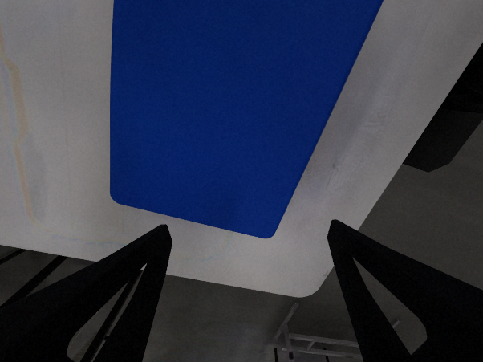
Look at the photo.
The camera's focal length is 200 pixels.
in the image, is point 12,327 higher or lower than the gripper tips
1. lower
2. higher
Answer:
1
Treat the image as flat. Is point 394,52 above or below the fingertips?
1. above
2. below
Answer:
1
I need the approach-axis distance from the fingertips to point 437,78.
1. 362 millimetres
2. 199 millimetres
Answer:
2
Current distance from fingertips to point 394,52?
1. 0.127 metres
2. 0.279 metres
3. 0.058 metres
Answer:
2
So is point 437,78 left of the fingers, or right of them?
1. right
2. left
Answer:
1
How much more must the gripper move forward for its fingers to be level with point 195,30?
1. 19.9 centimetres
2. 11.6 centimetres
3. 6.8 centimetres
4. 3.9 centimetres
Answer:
2
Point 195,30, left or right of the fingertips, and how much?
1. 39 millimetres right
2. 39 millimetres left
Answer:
2
